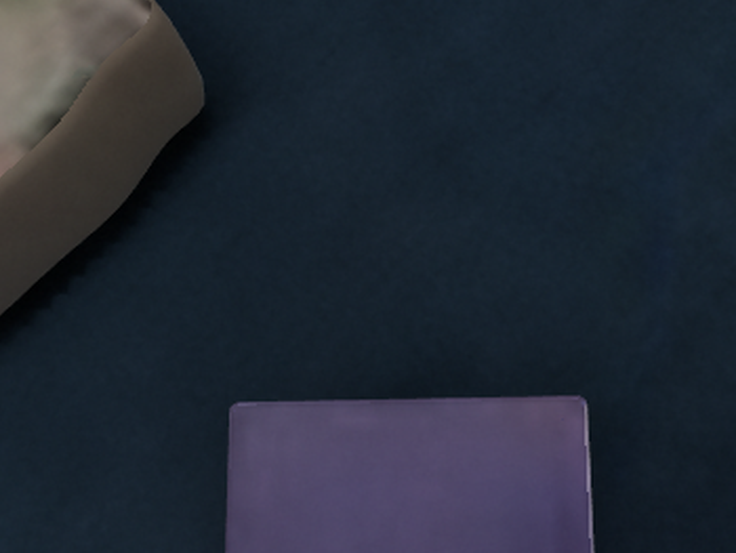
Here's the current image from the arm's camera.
Between pixel x=97, y=139 and pixel x=440, y=463, which is further from where the shot was taken?
1. pixel x=97, y=139
2. pixel x=440, y=463
1
Kindly provide the distance between pixel x=202, y=19 and pixel x=123, y=192.
1. 4.8 centimetres
2. 8.5 centimetres
1
Distance, pixel x=440, y=463 to pixel x=118, y=242?
1. 10.1 centimetres
2. 19.4 centimetres
3. 71.1 centimetres
4. 37.1 centimetres
1
How far off is pixel x=118, y=242 from whoever took this picture?
1. 19.2 centimetres
2. 38.4 centimetres
1
From this vantage point, how far off is pixel x=184, y=282?
1. 6.6 centimetres
2. 11.2 centimetres
3. 31.6 centimetres
4. 18.8 centimetres
4
Distance of pixel x=123, y=192 from the lens?
1. 32.0 centimetres
2. 18.7 centimetres
2
How far is pixel x=202, y=19 from me, looking through this camera?
1. 33.6 centimetres
2. 20.8 centimetres
3. 54.4 centimetres
4. 12.8 centimetres
2
